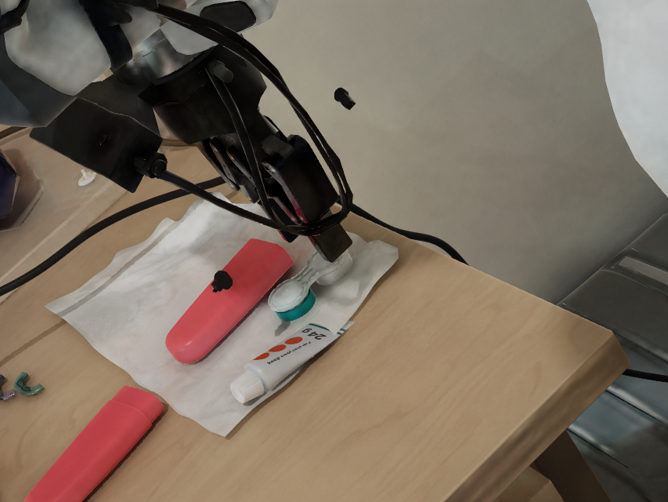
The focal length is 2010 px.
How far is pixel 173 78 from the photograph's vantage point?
124.5cm

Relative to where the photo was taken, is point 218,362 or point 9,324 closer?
point 218,362

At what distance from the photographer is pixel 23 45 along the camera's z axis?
42.32 inches

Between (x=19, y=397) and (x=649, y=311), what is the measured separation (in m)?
0.80

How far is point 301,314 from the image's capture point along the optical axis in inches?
53.64

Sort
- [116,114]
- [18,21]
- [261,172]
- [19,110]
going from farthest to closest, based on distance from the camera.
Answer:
[261,172] → [116,114] → [19,110] → [18,21]

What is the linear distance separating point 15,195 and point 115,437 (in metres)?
0.41

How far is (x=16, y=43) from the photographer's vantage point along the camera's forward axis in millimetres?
1065

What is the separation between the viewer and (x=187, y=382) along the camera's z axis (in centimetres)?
137.2

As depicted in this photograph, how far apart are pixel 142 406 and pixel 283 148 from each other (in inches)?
8.49

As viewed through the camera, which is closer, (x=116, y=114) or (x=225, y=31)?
(x=225, y=31)

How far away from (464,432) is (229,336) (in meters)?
0.26

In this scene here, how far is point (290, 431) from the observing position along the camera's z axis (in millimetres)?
1277

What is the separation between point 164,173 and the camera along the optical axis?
3.856ft

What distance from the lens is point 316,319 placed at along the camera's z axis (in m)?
1.35

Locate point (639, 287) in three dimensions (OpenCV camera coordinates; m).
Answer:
(0.317, 0.038, 2.093)

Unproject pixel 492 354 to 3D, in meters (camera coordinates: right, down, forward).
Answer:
(0.097, 0.063, 1.232)
